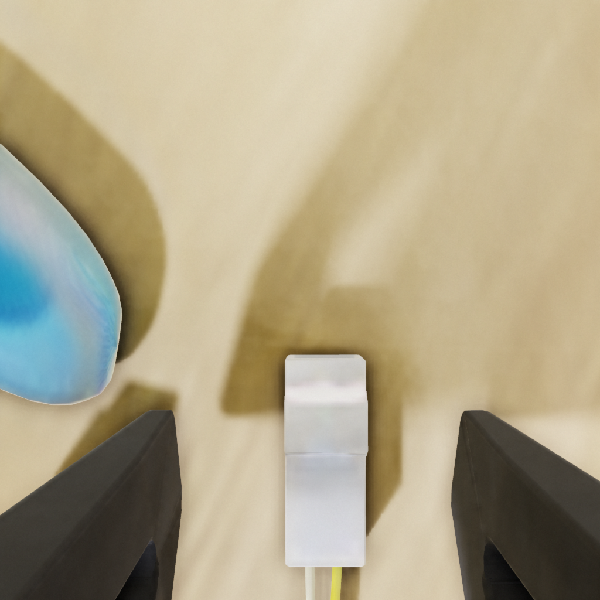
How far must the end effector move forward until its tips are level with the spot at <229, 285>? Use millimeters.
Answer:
Around 20 millimeters.
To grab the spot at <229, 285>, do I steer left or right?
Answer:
Left.
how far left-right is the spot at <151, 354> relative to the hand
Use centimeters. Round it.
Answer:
Left by 2 centimeters.
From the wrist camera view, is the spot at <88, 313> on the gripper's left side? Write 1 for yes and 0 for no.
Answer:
1
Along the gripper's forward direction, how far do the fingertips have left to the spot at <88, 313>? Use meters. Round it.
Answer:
Around 0.01 meters.
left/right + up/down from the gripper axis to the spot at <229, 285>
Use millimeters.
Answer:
Left by 12 millimeters, up by 13 millimeters.
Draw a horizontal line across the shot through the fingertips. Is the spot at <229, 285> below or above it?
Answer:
Above.
